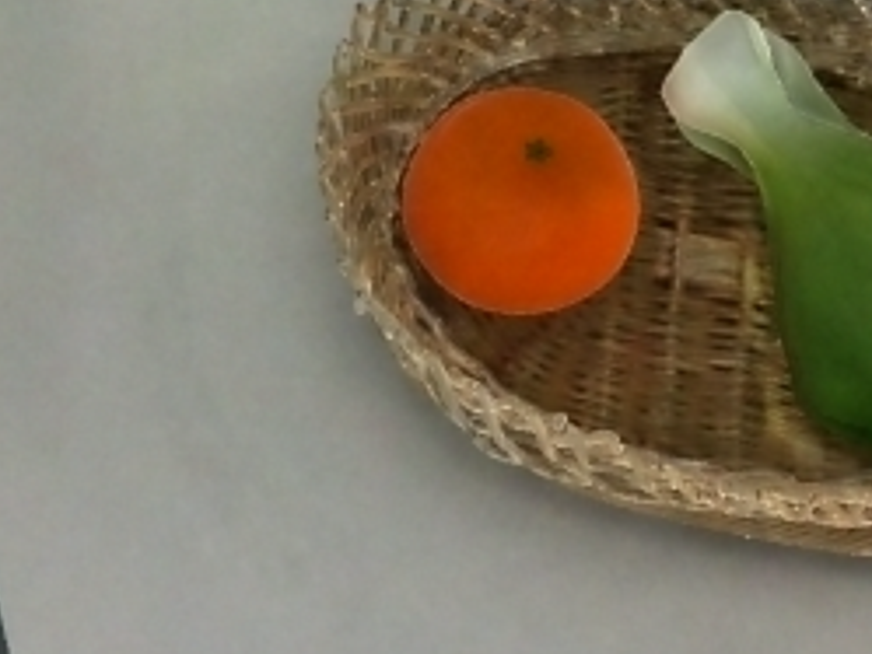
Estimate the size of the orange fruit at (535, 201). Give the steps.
Actual size ≈ 7.6 cm
Edges: (403, 201), (636, 201)
Size in the image = 636 - 403 = 233 px
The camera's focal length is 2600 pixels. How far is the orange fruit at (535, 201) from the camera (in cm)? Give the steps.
Depth = focal length × actual size / size in the image = 2600 × 7.6 / 233 = 84.8 cm
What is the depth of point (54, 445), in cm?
85.5
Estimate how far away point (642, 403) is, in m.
0.86
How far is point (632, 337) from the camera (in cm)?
87.6
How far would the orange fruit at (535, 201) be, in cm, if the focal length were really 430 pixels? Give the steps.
Depth = focal length × actual size / size in the image = 430 × 7.6 / 233 = 14.0 cm
